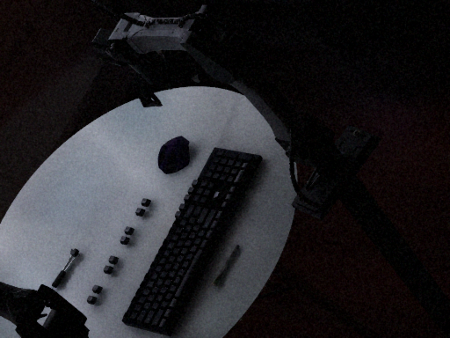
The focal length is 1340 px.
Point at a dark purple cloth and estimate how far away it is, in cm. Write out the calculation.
Position in the image: (173, 150)
Edge pixels: (173, 138), (173, 173)
Apparent size = 173 - 138 = 35 px
Actual size: about 8.1 cm
Distance = focal length * actual size / apparent size = 1340 * 8.1 / 35 = 310.1 cm
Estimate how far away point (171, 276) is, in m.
2.77
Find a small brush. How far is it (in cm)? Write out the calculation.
Position in the image: (222, 271)
Edge pixels: (213, 285), (239, 246)
Apparent size = sqrt((239 - 213)^2 + (285 - 246)^2) = 47 px
Actual size: about 10.1 cm
Distance = focal length * actual size / apparent size = 1340 * 10.1 / 47 = 288.0 cm
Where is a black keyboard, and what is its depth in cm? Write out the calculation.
Position in the image: (175, 286)
Edge pixels: (145, 330), (238, 151)
Apparent size = sqrt((238 - 145)^2 + (330 - 151)^2) = 202 px
Actual size: about 43.8 cm
Distance = focal length * actual size / apparent size = 1340 * 43.8 / 202 = 290.6 cm
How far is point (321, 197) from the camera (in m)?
2.70
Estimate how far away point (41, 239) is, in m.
3.08
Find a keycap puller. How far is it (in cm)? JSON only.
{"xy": [56, 284], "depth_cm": 295.5}
